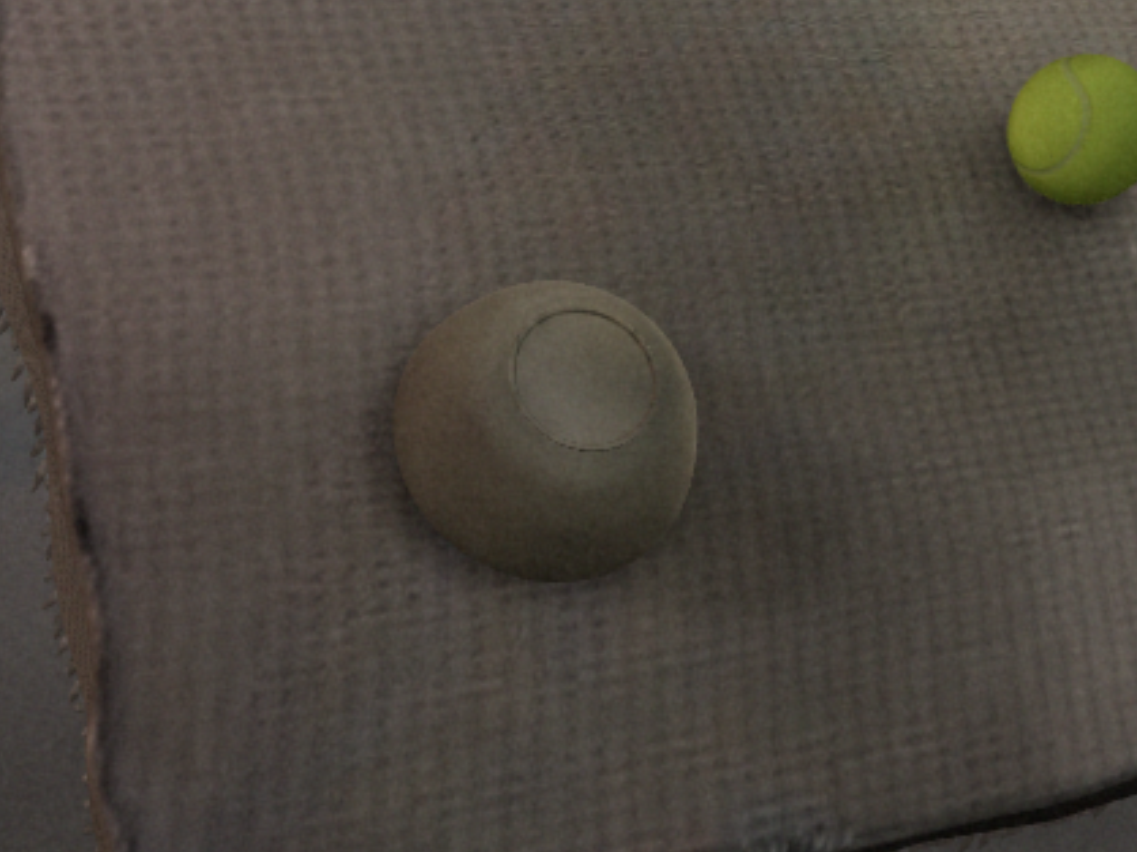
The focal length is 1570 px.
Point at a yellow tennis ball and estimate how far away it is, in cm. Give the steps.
Position in the image: (1092, 121)
Opposite edges: (1058, 57), (1111, 198)
Apparent size = √((1111 − 1058)² + (198 − 57)²) = 151 px
Physical size ≈ 6.6 cm
Depth = focal length × physical size / apparent size = 1570 × 6.6 / 151 = 68.6 cm
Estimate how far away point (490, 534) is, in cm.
56.2
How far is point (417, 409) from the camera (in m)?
0.569
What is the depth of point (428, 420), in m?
0.562
